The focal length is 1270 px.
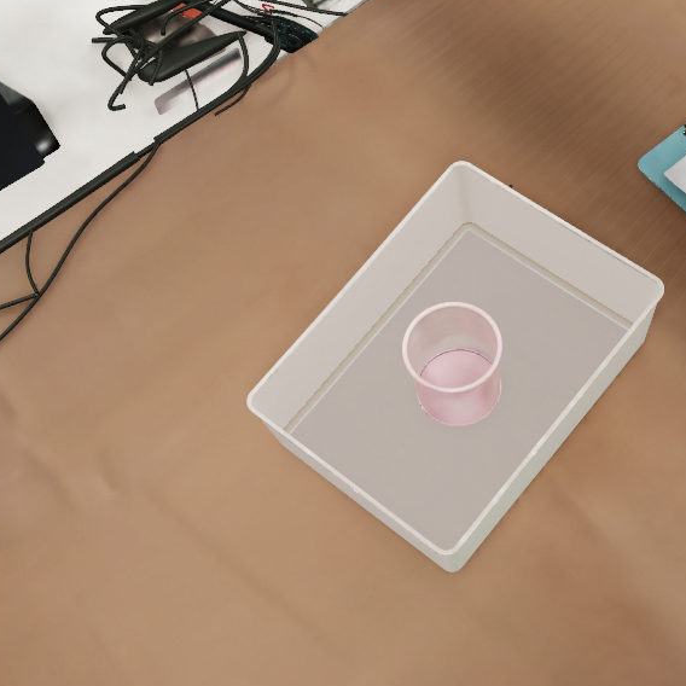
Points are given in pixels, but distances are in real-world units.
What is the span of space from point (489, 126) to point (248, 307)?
325mm

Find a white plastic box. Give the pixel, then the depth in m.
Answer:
(324, 401), 1.251 m

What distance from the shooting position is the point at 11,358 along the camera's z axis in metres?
1.328

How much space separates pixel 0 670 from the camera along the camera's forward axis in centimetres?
118.5

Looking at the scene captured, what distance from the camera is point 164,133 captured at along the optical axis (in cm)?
141.4

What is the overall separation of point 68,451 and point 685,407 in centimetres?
60.5

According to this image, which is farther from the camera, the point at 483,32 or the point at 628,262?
the point at 483,32

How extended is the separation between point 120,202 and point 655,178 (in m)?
0.571

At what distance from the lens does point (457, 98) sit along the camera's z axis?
1.384m

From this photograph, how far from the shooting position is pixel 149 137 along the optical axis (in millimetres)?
1428

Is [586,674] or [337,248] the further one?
[337,248]

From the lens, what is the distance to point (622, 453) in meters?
1.186

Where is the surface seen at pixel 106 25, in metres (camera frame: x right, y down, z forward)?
(-0.266, -0.357, 1.433)

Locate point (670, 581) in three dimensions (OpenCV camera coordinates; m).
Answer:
(0.292, 0.212, 1.129)

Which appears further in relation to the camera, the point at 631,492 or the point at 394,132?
the point at 394,132

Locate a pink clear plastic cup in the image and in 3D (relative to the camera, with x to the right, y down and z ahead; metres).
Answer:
(469, 381), at (0.123, 0.037, 1.235)

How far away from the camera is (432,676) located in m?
1.125

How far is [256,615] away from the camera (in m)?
1.172

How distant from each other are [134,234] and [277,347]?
0.708 ft
